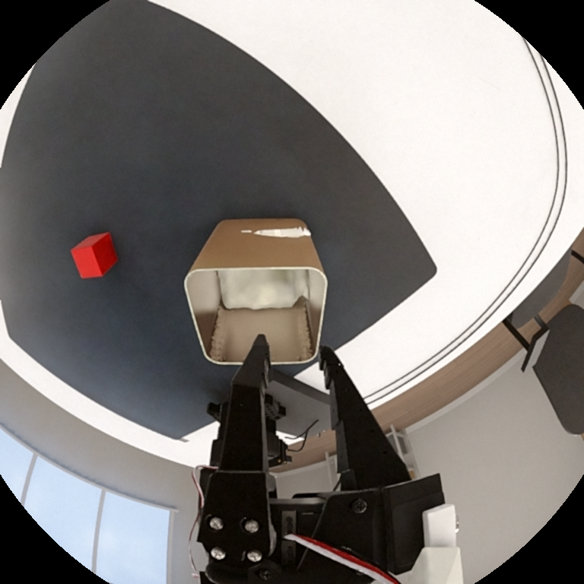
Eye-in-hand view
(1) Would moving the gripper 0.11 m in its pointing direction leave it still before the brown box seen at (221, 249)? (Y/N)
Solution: N
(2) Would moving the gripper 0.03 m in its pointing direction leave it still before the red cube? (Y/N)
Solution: Y
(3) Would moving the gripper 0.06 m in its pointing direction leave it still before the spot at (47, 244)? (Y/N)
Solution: Y
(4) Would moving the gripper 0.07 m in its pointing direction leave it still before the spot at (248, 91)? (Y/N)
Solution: Y
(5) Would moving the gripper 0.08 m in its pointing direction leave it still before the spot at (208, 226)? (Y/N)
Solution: Y
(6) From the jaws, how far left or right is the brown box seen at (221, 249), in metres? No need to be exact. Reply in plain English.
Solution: Close to 0.04 m to the left.
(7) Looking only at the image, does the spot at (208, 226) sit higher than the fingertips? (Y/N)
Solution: Y.
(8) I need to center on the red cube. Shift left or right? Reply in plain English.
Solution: Left for the red cube.
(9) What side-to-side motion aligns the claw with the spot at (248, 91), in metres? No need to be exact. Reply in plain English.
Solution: Around 0.03 m to the left.
